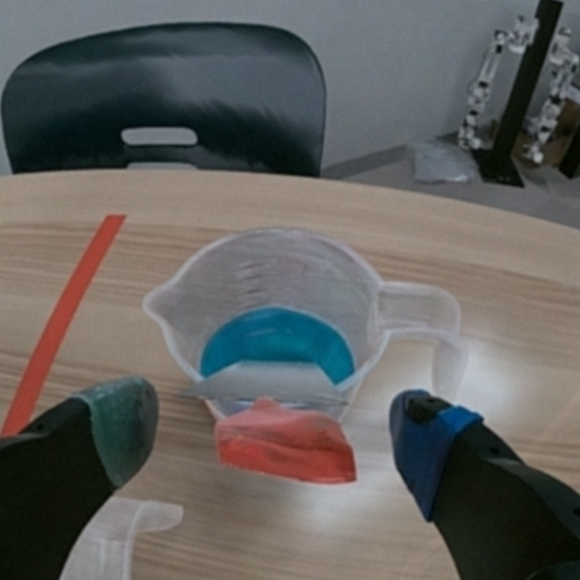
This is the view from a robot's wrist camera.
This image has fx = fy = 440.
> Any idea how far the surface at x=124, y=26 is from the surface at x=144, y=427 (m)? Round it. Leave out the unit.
1.01
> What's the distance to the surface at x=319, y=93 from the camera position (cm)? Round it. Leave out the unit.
43
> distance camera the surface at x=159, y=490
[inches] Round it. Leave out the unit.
8
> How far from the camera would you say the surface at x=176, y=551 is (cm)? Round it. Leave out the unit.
19
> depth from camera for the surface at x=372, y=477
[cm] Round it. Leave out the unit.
21
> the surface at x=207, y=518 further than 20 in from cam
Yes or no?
no
